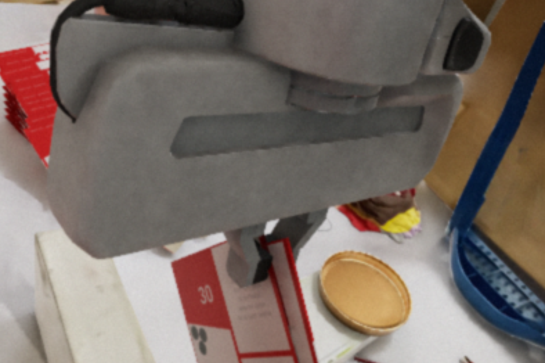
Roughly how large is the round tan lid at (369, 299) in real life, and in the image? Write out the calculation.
True span ~ 14.5 cm
Endpoints: (327, 257), (398, 328)
Apparent span = sqrt((398 - 327)**2 + (328 - 257)**2) = 100 px
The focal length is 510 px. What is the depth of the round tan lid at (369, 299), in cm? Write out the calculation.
Depth = focal length * true span / apparent span = 510 * 14.5 / 100 = 74.0 cm
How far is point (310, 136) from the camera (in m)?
0.217
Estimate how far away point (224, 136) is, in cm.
18.6
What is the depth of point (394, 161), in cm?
26.7
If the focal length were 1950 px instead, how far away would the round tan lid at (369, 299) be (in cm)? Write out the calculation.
Depth = focal length * true span / apparent span = 1950 * 14.5 / 100 = 282.8 cm
